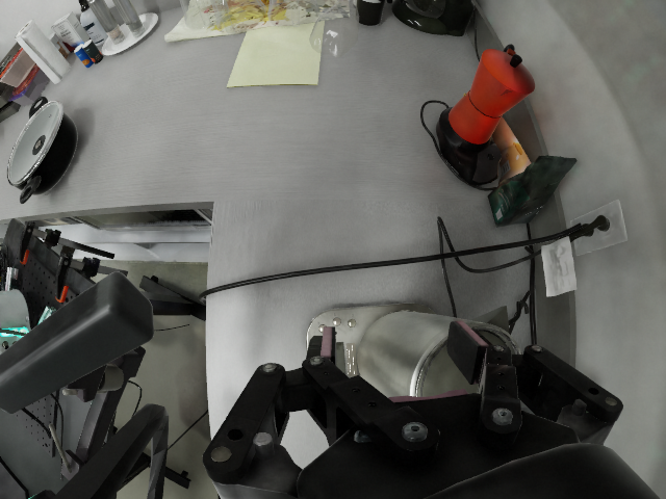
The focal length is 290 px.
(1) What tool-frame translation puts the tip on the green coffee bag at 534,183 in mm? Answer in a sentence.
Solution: Travel 309 millimetres to the right, 126 millimetres up and 268 millimetres forward.
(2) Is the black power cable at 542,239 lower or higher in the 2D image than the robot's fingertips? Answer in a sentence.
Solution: The black power cable at 542,239 is higher in the 2D image.
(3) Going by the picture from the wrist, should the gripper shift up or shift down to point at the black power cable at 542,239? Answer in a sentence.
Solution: Go up.
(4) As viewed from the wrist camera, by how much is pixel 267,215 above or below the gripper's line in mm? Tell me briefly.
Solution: Approximately 58 millimetres up.
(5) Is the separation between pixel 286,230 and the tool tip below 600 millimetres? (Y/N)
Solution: Y
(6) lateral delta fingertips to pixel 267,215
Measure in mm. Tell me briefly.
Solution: Should be 153 millimetres to the left.
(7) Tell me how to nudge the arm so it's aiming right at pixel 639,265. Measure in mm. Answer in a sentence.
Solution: Go 406 millimetres to the right and 14 millimetres up.
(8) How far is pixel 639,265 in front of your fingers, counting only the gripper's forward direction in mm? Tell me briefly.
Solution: Roughly 93 millimetres ahead of the tips.
